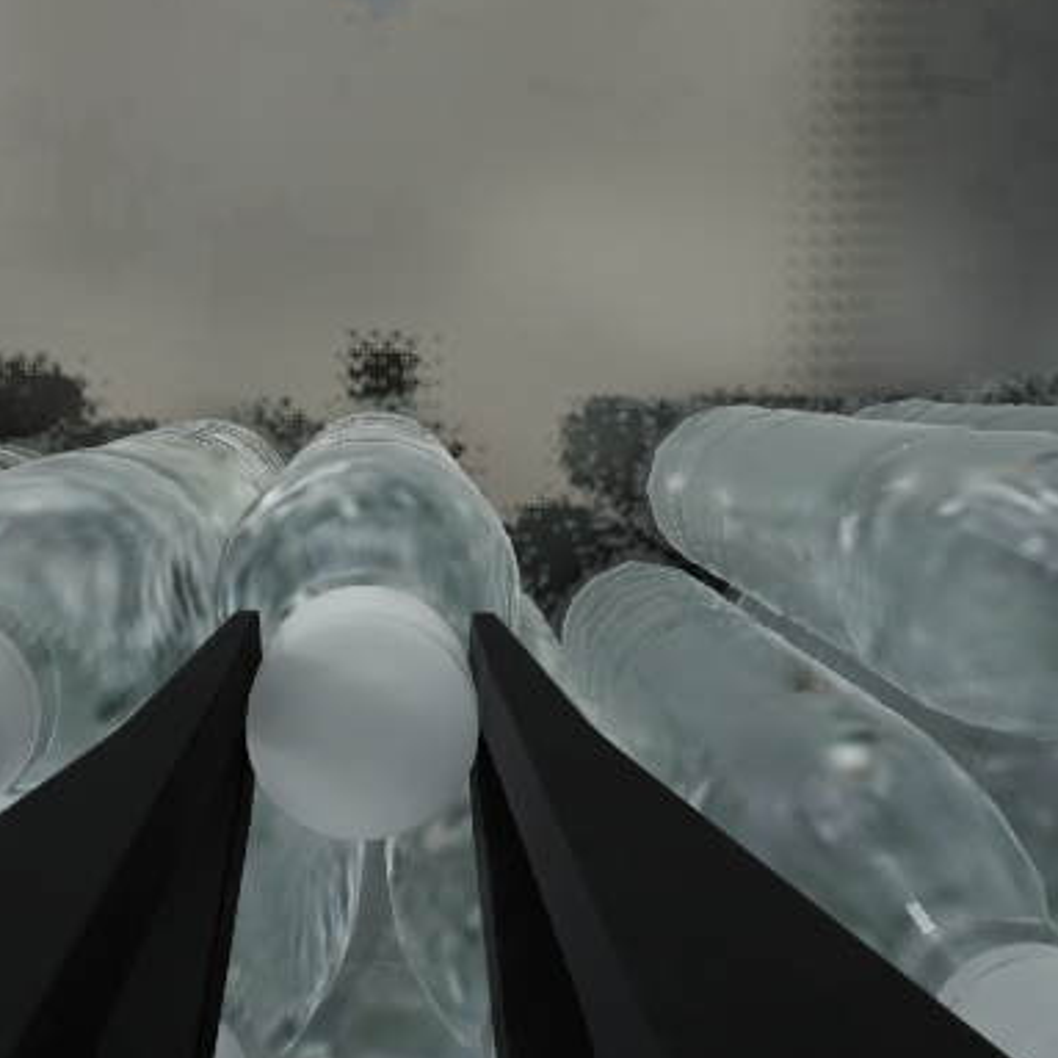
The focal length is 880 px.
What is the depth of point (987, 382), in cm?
31.9
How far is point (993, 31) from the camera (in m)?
0.308
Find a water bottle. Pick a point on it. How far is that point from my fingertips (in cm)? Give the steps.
Where the fingertips would meet: at (364, 651), depth: about 11.7 cm
Water bottle: at (929, 531), depth: about 15.7 cm
Ahead = object depth - fingertip depth = 15.7 - 11.7 = 4.0 cm
Right of the fingertips: about 9.8 cm
Down from the fingertips: about -1.2 cm
Total distance = sqrt(ahead^2 + right^2 + down^2) = sqrt(4.0^2 + 9.8^2 + (-1.2)^2) = 10.7 cm
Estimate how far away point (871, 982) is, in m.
0.051
